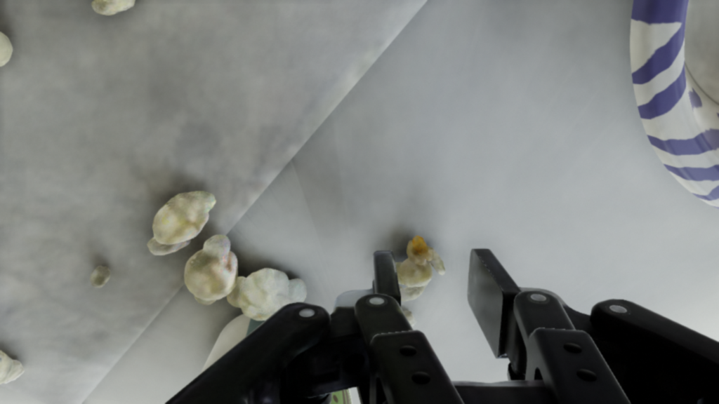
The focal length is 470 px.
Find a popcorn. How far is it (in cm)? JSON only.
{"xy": [215, 275], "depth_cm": 17.0}
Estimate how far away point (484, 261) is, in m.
0.154
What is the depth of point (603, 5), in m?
0.144
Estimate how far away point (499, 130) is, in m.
0.163
